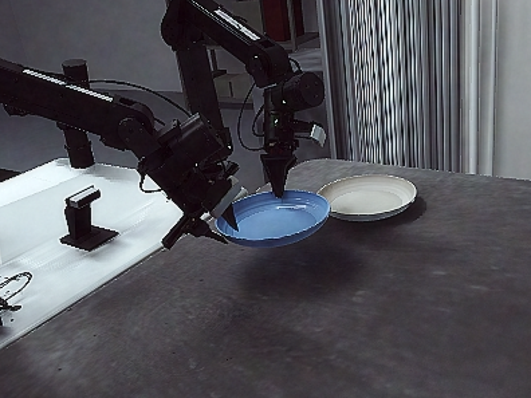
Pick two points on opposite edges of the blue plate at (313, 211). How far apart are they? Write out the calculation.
True size ≈ 19.7 cm
Opposite edges: (214, 223), (328, 215)
Size in pixels = sqrt((328 - 214)^2 + (223 - 215)^2) = 114 px
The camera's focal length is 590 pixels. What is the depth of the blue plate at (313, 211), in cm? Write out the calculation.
Distance from the camera = focal length * true size / size in pixels = 590 * 19.7 / 114 = 102.0 cm
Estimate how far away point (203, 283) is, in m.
1.015
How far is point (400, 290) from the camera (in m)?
0.909
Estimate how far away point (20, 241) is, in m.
1.268
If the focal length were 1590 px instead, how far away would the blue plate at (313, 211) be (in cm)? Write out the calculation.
Distance from the camera = focal length * true size / size in pixels = 1590 * 19.7 / 114 = 274.8 cm
